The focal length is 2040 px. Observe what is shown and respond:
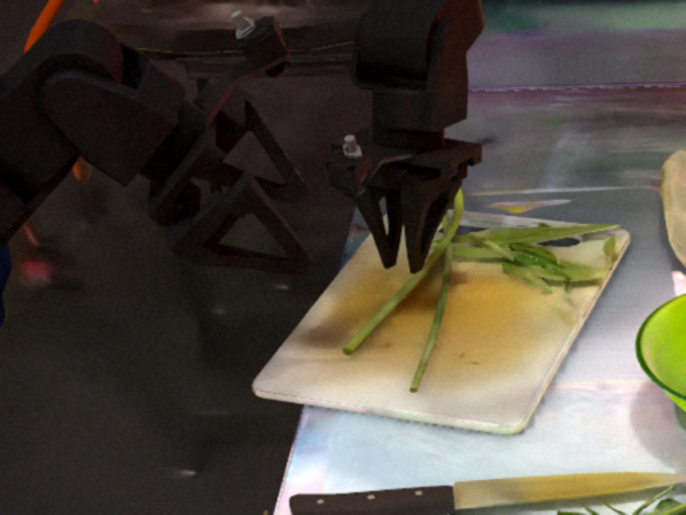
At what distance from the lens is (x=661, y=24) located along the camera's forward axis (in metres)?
2.07

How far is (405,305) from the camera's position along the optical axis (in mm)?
1596

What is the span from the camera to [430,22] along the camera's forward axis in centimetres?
150.6

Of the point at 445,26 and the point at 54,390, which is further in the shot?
the point at 54,390

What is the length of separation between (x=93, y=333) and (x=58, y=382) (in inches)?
5.99

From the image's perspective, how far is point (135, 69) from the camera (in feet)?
4.29

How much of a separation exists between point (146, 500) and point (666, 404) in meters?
1.54

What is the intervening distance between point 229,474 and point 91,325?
0.52 meters

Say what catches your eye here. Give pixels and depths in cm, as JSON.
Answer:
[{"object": "kitchen knife", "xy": [412, 496], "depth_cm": 135.6}, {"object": "long green vegetable stalk", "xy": [377, 318], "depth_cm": 156.5}]

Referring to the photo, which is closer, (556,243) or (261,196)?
(261,196)

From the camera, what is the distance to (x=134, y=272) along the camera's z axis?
3493mm

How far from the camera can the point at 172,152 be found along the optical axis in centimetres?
128.3

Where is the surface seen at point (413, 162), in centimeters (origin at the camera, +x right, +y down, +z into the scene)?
(5.3, -7.1, 153.0)

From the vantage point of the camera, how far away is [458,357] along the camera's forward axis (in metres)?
1.52

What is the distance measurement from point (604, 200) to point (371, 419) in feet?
1.23

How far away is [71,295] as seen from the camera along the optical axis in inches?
135.45

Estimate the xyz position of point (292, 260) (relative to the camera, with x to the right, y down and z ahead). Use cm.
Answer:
(-3.2, 0.2, 129.2)

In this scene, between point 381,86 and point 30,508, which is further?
point 30,508
